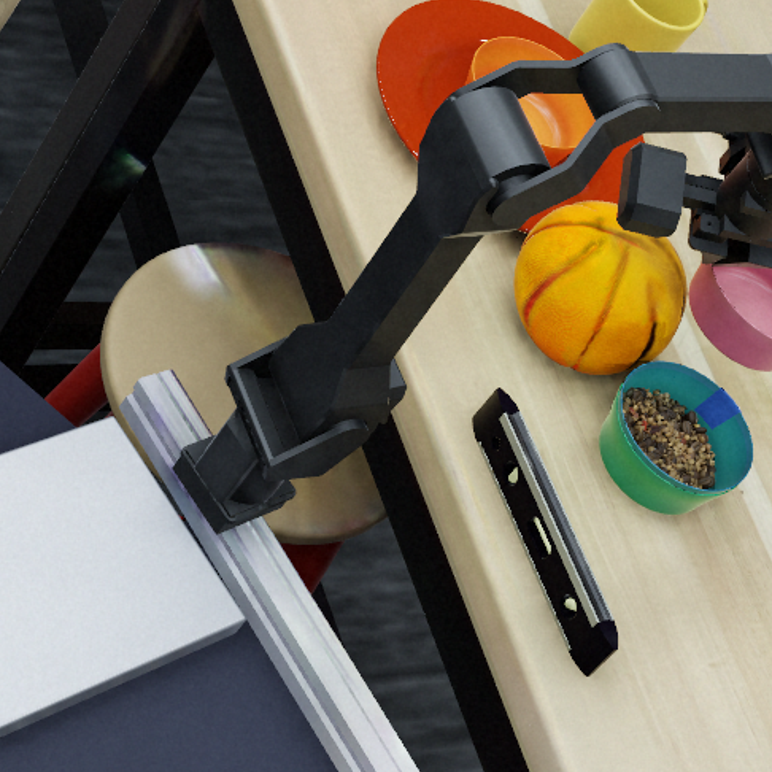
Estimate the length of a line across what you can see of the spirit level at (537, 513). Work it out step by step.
True size ≈ 21.9 cm
Edge pixels: (487, 399), (603, 663)
Size in the image = √((603 - 487)² + (663 - 399)²) = 288 px
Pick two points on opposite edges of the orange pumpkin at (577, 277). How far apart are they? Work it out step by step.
True size ≈ 13.7 cm
Edge pixels: (524, 242), (671, 339)
Size in the image = √((671 - 524)² + (339 - 242)²) = 176 px
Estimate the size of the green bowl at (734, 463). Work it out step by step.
True size ≈ 11.7 cm
Edge pixels: (619, 387), (725, 493)
Size in the image = √((725 - 619)² + (493 - 387)²) = 150 px
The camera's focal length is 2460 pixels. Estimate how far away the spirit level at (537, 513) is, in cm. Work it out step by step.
Distance from the camera = focal length · true size / size in the image = 2460 · 21.9 / 288 = 187.1 cm
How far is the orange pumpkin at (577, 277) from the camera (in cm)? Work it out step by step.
Distance from the camera = focal length · true size / size in the image = 2460 · 13.7 / 176 = 191.5 cm
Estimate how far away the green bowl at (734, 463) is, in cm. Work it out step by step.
Distance from the camera = focal length · true size / size in the image = 2460 · 11.7 / 150 = 191.9 cm
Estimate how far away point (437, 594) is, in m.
1.84
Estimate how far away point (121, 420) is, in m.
2.10
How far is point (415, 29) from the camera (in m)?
2.06
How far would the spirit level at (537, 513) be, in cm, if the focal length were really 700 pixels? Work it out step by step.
Distance from the camera = focal length · true size / size in the image = 700 · 21.9 / 288 = 53.2 cm
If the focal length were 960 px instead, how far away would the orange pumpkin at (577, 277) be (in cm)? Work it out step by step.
Distance from the camera = focal length · true size / size in the image = 960 · 13.7 / 176 = 74.7 cm
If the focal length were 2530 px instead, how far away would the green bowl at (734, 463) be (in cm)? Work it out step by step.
Distance from the camera = focal length · true size / size in the image = 2530 · 11.7 / 150 = 197.3 cm
